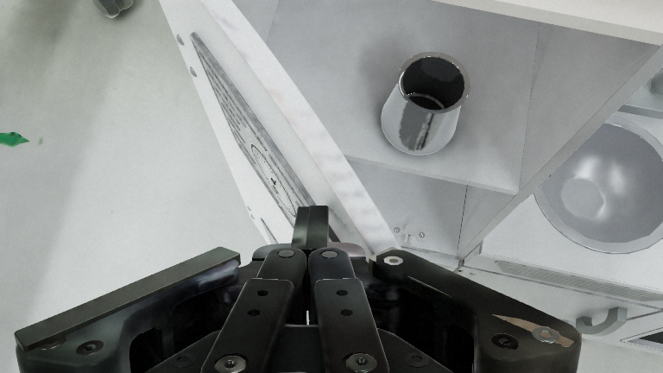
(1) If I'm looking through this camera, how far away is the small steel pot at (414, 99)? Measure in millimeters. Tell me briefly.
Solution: 498 millimetres, roughly.
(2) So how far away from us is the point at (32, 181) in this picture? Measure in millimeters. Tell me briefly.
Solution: Around 1127 millimetres.
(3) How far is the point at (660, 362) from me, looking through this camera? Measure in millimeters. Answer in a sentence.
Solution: It's about 1028 millimetres away.
